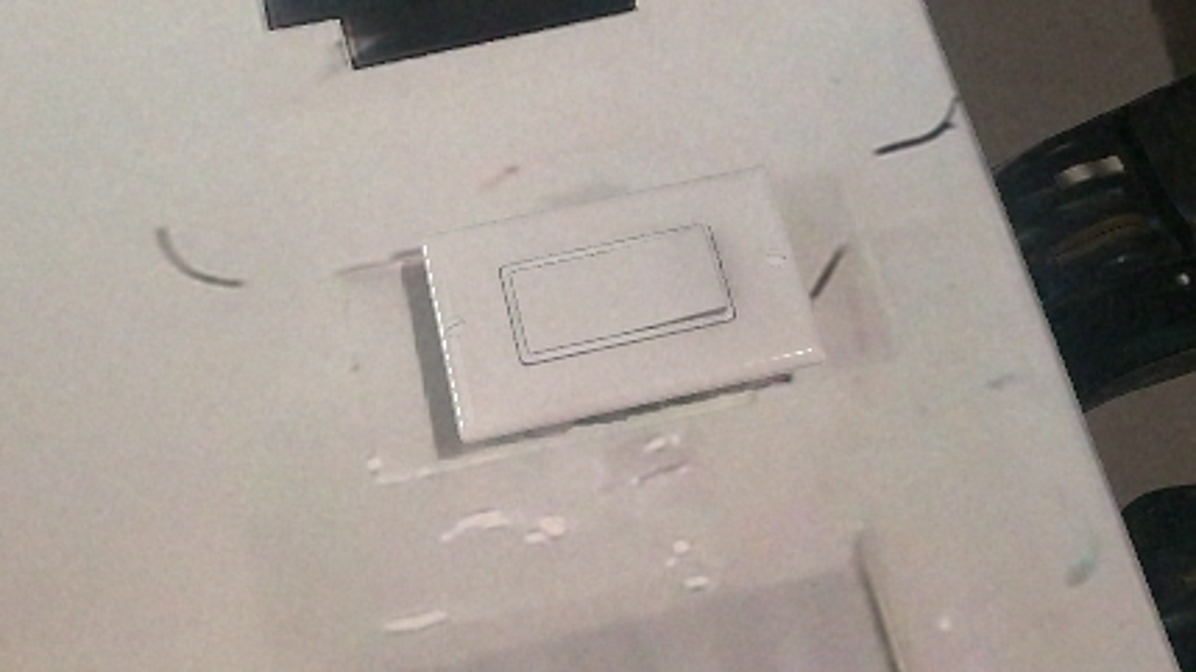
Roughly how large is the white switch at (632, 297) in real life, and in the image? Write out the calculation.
Actual size ≈ 10.9 cm
Opposite edges: (440, 340), (796, 262)
Size in the image = sqrt((796 - 440)^2 + (340 - 262)^2) = 364 px
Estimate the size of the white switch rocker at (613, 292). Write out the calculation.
Actual size ≈ 6.0 cm
Opposite edges: (518, 316), (715, 268)
Size in the image = sqrt((715 - 518)^2 + (316 - 268)^2) = 203 px
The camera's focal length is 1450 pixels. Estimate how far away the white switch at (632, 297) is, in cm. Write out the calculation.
Depth = focal length * actual size / size in the image = 1450 * 10.9 / 364 = 43.4 cm
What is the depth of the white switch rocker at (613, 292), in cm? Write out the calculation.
Depth = focal length * actual size / size in the image = 1450 * 6.0 / 203 = 42.9 cm
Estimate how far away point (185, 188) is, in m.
0.480
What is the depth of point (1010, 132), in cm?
134.3
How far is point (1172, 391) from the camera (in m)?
1.236
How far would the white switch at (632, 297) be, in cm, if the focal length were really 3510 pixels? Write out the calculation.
Depth = focal length * actual size / size in the image = 3510 * 10.9 / 364 = 105.1 cm
